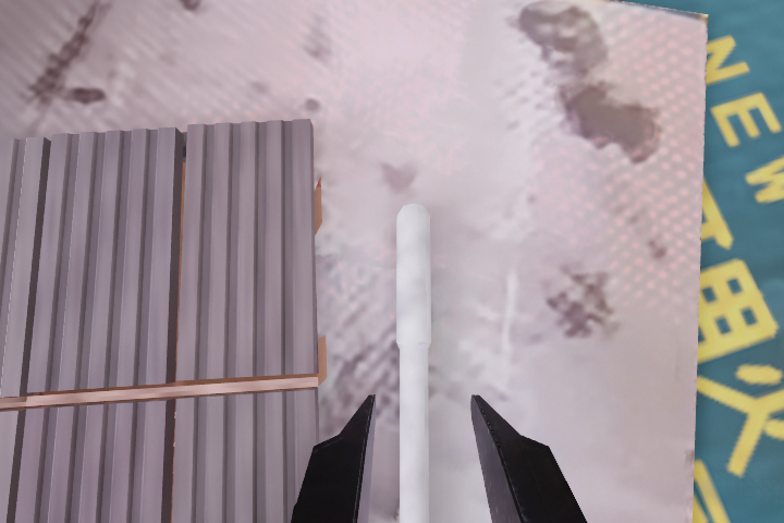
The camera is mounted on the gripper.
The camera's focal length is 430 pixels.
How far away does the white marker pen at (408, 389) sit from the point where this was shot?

Approximately 148 mm

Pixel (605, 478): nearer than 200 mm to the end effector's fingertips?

Yes

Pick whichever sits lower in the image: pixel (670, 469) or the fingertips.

Pixel (670, 469)

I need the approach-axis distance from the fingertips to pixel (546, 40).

Approximately 85 mm

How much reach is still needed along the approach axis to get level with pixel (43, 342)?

Approximately 19 mm

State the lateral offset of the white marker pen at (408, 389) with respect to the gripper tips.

Left: 4 mm

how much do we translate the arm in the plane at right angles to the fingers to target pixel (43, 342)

Left: 130 mm and up: 11 mm

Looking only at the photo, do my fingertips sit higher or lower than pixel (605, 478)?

Higher

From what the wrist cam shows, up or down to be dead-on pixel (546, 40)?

Up

